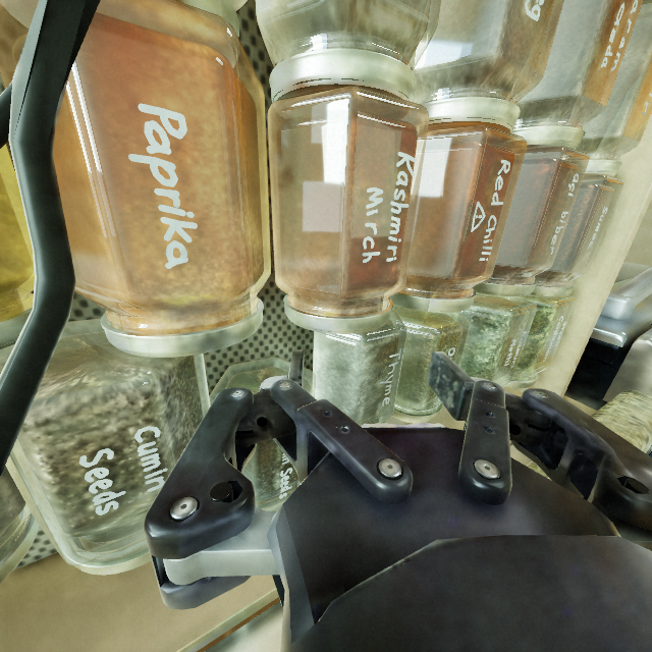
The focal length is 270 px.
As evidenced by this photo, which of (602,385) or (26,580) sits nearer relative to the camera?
(26,580)

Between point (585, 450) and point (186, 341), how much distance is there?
0.142 meters

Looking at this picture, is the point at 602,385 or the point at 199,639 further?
the point at 602,385

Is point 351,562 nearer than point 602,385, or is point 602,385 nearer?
point 351,562

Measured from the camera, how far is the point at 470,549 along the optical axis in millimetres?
37

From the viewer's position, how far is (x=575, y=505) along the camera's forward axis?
0.228 ft

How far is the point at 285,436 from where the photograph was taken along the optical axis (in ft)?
0.387

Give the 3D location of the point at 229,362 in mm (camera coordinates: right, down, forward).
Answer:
(-64, 24, 181)

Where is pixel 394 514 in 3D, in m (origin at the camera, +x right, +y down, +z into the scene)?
(0.017, 0.045, 0.066)

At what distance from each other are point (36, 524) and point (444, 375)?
21.4 centimetres

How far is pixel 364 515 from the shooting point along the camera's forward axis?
65 millimetres

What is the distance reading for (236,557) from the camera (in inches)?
2.49

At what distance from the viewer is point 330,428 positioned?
0.084 m

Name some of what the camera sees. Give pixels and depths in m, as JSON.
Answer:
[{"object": "red spice jar", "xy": [325, 217], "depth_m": 0.114}]

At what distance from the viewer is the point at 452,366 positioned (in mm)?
141

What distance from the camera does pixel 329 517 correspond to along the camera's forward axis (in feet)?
0.214

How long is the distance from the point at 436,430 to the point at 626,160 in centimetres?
31.7
